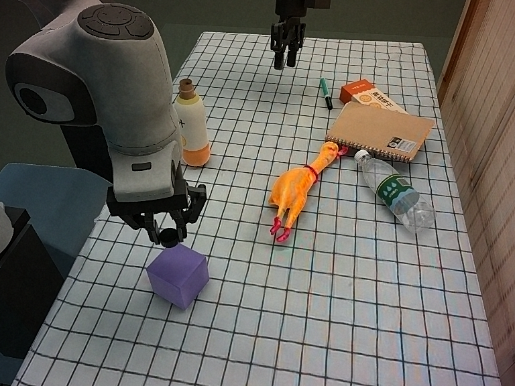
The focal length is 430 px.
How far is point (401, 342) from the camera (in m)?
0.689
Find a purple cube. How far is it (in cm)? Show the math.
Pixel: (179, 280)
Edge pixels: (160, 296), (196, 251)
Apparent span = sqrt((196 - 160)**2 + (296 - 251)**2) = 58 px
Real span ~ 10.2 cm
Depth = focal length * real span / apparent span = 430 * 10.2 / 58 = 75.6 cm
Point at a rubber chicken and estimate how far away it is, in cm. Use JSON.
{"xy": [287, 192], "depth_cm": 84.6}
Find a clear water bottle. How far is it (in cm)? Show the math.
Pixel: (387, 191)
Edge pixels: (360, 158), (429, 227)
Apparent span = sqrt((429 - 360)**2 + (227 - 158)**2) = 98 px
Real span ~ 20.7 cm
Depth = focal length * real span / apparent span = 430 * 20.7 / 98 = 90.8 cm
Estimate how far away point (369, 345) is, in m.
0.687
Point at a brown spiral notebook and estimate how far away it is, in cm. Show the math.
Pixel: (365, 121)
Edge pixels: (336, 119), (423, 142)
Apparent span = sqrt((423 - 336)**2 + (142 - 119)**2) = 90 px
Real span ~ 20.3 cm
Depth = focal length * real span / apparent span = 430 * 20.3 / 90 = 97.0 cm
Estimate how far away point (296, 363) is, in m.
0.668
